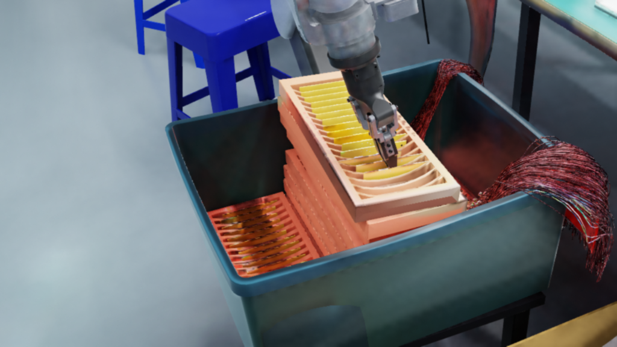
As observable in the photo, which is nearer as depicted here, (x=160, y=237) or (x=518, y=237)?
(x=518, y=237)

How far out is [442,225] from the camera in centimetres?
93.0

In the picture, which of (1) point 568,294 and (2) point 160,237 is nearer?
(1) point 568,294

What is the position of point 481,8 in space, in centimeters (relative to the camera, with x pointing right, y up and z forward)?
(30.9, 29.5, 125.0)

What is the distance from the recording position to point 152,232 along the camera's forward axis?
192.6cm

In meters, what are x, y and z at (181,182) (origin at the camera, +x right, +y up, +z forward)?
(-0.385, -0.026, 2.106)

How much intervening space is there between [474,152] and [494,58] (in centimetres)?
138.9

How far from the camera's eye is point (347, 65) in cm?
87.1

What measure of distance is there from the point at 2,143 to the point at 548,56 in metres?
1.945

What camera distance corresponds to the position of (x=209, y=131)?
1.203 meters

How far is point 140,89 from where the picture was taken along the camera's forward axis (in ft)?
8.558

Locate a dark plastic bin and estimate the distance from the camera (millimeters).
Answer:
(487, 245), 1008 millimeters

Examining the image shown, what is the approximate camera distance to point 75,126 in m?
2.431

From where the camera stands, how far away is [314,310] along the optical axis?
37.31 inches

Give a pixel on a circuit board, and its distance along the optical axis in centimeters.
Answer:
(373, 173), 97.6 centimeters

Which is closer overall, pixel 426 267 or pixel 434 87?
pixel 426 267

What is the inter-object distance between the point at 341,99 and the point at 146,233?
3.200 feet

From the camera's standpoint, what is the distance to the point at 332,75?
1.208 metres

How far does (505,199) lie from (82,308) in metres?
1.157
